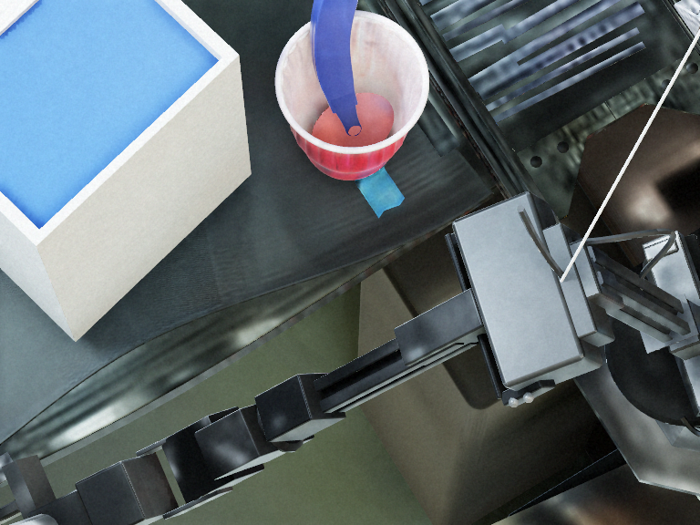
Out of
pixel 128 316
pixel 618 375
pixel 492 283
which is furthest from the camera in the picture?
pixel 128 316

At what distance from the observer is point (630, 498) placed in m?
1.849

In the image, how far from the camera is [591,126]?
173.5 cm

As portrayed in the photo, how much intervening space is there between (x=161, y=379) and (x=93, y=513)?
218 millimetres

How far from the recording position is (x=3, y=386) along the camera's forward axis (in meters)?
1.684

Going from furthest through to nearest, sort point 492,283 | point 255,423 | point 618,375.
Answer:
point 618,375 → point 255,423 → point 492,283

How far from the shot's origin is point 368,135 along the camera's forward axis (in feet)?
5.623

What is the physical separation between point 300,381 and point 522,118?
0.398 metres

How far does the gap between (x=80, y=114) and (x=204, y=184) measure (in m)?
0.166

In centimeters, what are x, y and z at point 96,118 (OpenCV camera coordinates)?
(-15.1, -8.6, 148.6)

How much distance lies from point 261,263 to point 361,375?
1.051ft

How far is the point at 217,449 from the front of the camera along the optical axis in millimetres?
1443

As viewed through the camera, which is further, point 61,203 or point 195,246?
point 195,246

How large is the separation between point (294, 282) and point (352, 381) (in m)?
0.306

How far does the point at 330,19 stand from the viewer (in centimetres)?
162.5

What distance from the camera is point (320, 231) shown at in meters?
1.715

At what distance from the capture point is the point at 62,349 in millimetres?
1691

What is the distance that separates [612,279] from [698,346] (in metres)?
0.179

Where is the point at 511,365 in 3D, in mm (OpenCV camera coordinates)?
(85, 54, 1316)

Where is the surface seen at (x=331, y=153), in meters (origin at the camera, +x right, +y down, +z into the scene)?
(-0.012, -0.072, 1.647)

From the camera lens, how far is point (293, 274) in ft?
5.598

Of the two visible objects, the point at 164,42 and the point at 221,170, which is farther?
the point at 221,170
